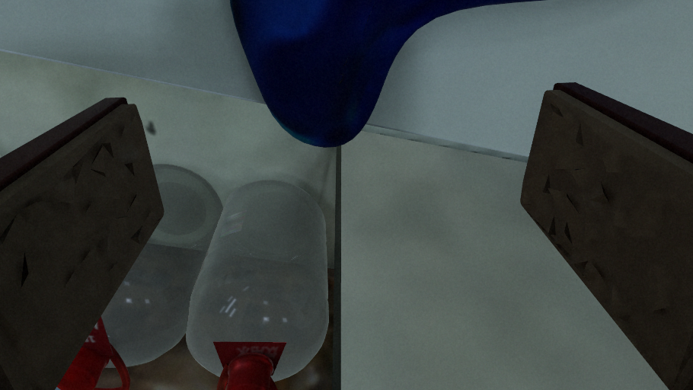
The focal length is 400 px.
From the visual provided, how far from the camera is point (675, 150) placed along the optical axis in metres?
0.046

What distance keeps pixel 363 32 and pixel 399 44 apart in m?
0.011

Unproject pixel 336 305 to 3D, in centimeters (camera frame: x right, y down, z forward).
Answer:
(-1.7, 16.9, 63.2)

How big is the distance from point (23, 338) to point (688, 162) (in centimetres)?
7.1

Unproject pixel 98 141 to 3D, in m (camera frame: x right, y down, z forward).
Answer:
(-0.035, -0.008, 0.054)

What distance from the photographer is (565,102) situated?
0.203 feet

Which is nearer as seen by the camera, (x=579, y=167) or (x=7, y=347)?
(x=7, y=347)

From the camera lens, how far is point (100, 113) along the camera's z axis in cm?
5.8

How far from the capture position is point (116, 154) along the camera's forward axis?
0.191ft

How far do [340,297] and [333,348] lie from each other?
0.072m

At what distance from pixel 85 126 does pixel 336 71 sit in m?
0.084

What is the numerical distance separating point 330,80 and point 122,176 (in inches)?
3.22

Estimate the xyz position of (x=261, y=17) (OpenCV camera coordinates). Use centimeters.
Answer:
(-2.8, -5.8, 12.7)

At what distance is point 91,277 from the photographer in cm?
5.2

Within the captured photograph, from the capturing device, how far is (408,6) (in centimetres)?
11.3

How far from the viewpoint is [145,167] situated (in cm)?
6.7

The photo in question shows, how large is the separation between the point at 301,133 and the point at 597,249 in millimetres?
105

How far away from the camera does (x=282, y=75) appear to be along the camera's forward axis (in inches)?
5.30

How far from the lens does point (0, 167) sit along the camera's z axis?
4.3 centimetres

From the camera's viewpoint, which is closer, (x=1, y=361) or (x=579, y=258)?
(x=1, y=361)
